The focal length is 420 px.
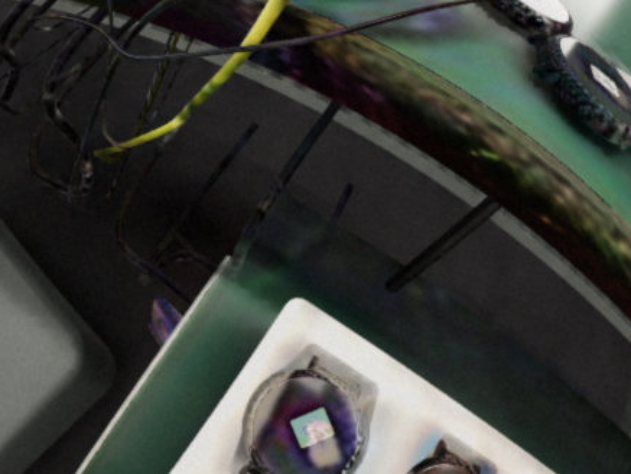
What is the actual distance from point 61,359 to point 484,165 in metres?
0.548

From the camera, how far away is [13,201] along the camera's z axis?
31.94 inches

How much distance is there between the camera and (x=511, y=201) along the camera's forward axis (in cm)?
12.2

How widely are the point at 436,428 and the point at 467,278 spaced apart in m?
0.888

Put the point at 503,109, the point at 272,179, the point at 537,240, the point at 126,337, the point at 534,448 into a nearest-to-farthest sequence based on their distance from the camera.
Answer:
the point at 503,109, the point at 534,448, the point at 126,337, the point at 537,240, the point at 272,179

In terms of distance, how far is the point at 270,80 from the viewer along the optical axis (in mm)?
888

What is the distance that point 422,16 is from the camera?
123mm

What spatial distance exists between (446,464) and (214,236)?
0.788m

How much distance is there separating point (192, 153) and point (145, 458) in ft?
2.903

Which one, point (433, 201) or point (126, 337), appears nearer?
point (126, 337)

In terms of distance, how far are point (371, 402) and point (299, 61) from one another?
0.123 meters

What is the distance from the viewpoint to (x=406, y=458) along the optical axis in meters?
0.140

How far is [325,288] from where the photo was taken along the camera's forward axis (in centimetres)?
21.5

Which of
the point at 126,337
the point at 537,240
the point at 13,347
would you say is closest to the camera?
the point at 13,347

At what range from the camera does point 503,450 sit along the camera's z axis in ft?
0.492

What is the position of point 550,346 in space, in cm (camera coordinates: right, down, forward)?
(62.9, 25.2, 95.7)

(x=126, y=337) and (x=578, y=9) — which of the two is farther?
(x=126, y=337)

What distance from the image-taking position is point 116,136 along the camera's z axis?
0.944m

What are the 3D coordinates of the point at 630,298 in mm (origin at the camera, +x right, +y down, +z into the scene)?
(111, 15, 117)

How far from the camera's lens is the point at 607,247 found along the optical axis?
0.110 meters

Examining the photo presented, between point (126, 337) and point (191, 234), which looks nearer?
point (126, 337)

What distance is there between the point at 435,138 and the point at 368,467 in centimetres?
11.4

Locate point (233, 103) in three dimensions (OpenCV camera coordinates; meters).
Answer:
(-0.204, -0.358, 1.057)
